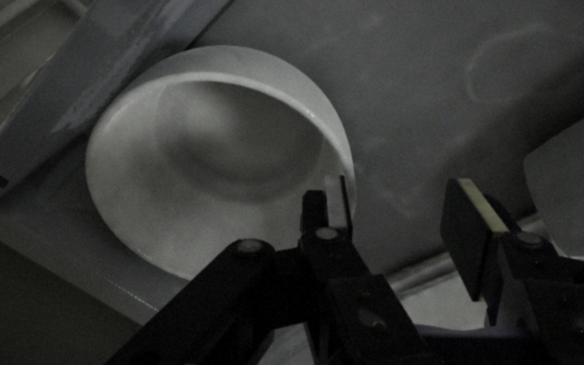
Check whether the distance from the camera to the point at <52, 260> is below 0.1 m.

Nope.

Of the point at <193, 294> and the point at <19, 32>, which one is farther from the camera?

point at <19, 32>

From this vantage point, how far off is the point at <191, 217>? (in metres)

0.227

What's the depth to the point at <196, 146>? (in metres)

0.232

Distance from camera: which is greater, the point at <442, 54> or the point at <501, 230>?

point at <442, 54>

